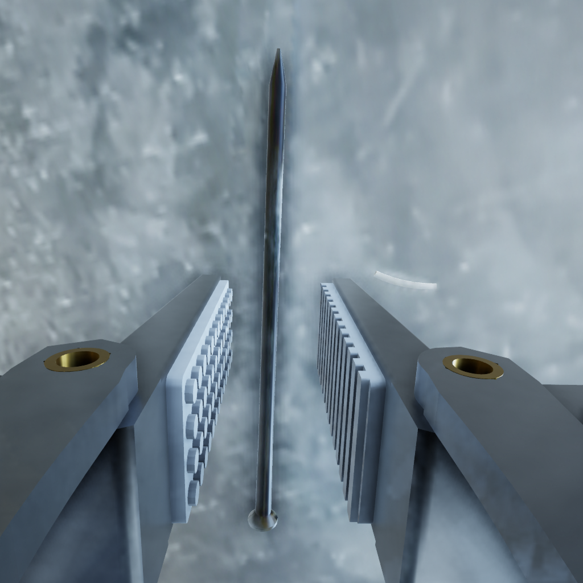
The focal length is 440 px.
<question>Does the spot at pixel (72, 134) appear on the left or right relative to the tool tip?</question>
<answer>I'd say left.</answer>
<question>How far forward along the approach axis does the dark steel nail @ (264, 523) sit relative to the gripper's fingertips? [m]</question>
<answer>It's 0.008 m.</answer>
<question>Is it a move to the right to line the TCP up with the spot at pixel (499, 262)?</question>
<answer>yes</answer>
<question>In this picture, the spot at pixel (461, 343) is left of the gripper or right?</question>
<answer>The spot at pixel (461, 343)? right.</answer>
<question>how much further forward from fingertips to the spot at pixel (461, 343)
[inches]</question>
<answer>Close to 0.6 in.</answer>
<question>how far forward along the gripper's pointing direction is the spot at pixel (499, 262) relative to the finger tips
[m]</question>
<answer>0.016 m.</answer>
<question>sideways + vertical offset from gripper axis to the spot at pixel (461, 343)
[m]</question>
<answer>It's 0.054 m to the right and 0.011 m down.</answer>
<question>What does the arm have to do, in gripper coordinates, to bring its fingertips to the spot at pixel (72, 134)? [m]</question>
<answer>In the tool frame, the offset from the fingertips to the spot at pixel (72, 134) is 0.050 m to the left, 0.045 m up and 0.016 m forward.</answer>
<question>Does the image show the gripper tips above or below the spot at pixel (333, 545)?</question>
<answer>In the image, the gripper tips are above the spot at pixel (333, 545).</answer>
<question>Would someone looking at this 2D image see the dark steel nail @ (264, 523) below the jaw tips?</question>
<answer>Yes.</answer>
